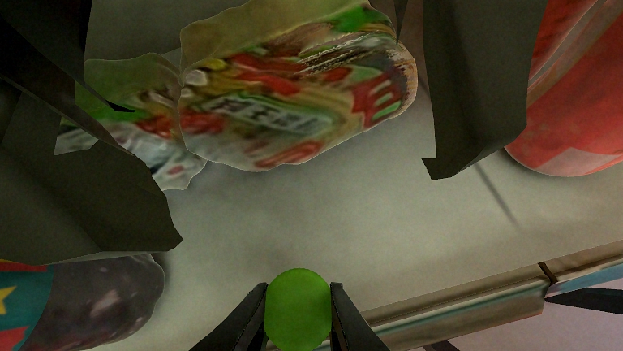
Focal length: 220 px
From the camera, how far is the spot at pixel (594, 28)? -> 10 centimetres or so.
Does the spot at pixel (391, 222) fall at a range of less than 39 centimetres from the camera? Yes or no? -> Yes.
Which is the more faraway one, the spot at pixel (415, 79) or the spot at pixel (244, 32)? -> The spot at pixel (244, 32), by depth.
